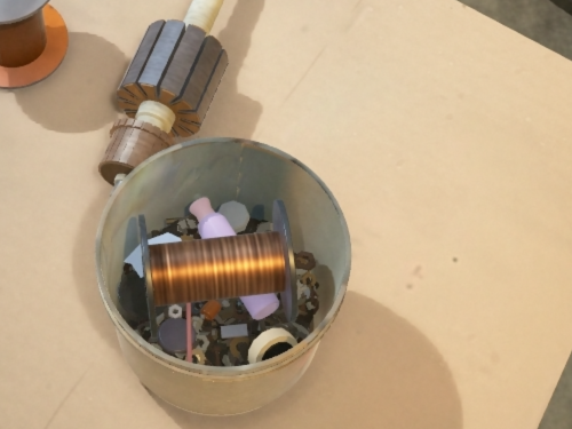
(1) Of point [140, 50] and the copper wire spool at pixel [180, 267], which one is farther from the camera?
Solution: Point [140, 50].
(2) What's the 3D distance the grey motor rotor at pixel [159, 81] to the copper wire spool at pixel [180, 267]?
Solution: 12.2 centimetres.
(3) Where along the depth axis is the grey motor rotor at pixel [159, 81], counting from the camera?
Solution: 70.4 centimetres.
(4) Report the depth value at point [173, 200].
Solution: 67.6 centimetres.
